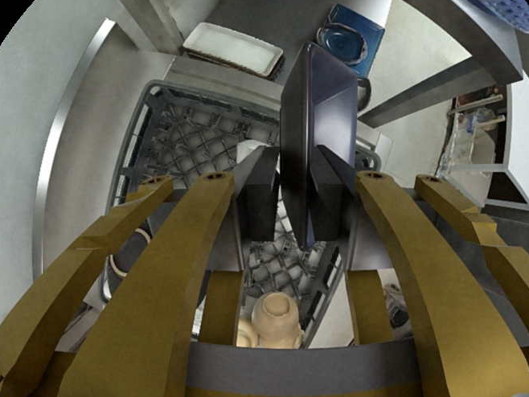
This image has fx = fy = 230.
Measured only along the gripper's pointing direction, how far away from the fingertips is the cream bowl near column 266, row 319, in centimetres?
13.1 centimetres.
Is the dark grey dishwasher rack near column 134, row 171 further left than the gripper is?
Yes.
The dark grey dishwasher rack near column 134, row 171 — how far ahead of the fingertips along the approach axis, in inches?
10.5 inches.
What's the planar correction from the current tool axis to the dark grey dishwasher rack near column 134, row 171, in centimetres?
Left: 32.3 centimetres / down: 6.8 centimetres.
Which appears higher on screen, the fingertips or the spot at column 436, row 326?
The fingertips.
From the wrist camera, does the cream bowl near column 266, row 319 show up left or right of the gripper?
Left.
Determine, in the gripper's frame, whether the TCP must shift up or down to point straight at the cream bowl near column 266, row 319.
Down.
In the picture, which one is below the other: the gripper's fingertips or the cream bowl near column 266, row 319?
The cream bowl near column 266, row 319.
